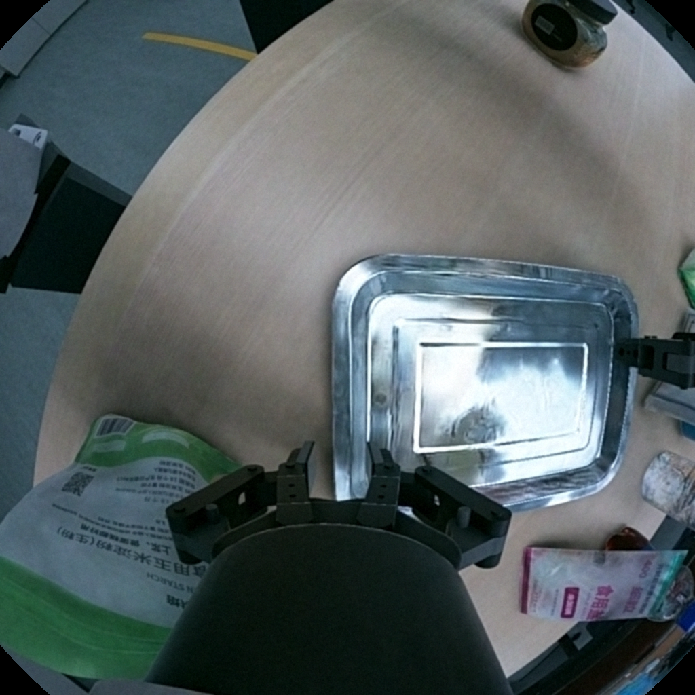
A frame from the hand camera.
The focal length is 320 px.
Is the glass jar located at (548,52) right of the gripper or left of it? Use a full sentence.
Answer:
To grasp the glass jar located at (548,52), the jaws have to slide right.
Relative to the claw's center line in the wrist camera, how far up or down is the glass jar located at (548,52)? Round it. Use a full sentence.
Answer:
Relative to where the jaws point in the wrist view, the glass jar located at (548,52) is 38 cm up.
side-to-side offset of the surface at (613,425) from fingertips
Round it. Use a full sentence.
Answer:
Compared with the fingertips, the surface at (613,425) sits off to the side by 24 cm right.
